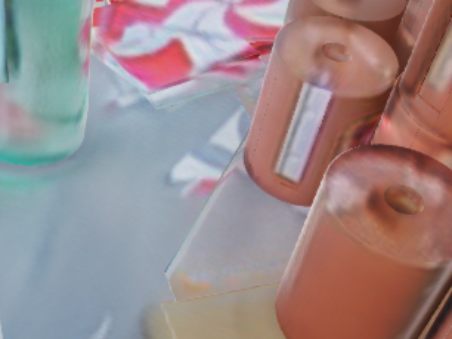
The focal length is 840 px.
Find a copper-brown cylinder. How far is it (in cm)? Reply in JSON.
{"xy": [328, 307], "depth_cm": 42.1}
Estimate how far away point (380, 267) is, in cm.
38.7
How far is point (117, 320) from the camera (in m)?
0.460
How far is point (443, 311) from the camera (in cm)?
42.1
